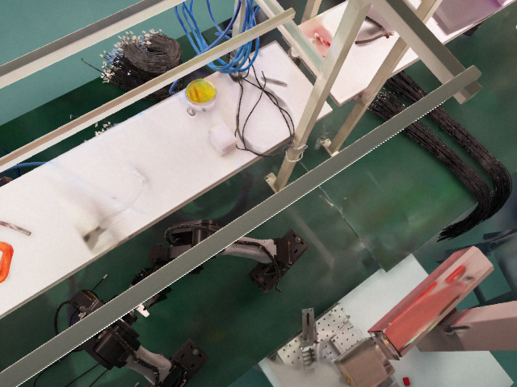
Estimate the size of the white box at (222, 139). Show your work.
Real size: about 8.2 cm
Edge pixels: (213, 127), (232, 151)
Size in the image = sqrt((232 - 213)^2 + (151 - 127)^2) = 31 px
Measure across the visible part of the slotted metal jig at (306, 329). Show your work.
Real size: about 19.4 cm
Edge pixels: (305, 308), (310, 369)
Size in the image = sqrt((310 - 305)^2 + (369 - 308)^2) = 61 px
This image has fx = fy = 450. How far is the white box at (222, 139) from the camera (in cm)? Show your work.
Distance = focal length * real size / size in the image = 450 * 8.2 / 31 = 119.0 cm
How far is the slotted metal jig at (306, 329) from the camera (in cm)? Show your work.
Distance = focal length * real size / size in the image = 450 * 19.4 / 61 = 143.1 cm
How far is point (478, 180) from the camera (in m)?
1.753
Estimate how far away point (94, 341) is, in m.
0.951
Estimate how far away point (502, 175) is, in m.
1.767
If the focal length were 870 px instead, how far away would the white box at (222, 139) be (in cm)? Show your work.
Distance = focal length * real size / size in the image = 870 * 8.2 / 31 = 230.1 cm
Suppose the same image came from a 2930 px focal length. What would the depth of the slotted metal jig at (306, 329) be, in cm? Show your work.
Distance = focal length * real size / size in the image = 2930 * 19.4 / 61 = 931.8 cm
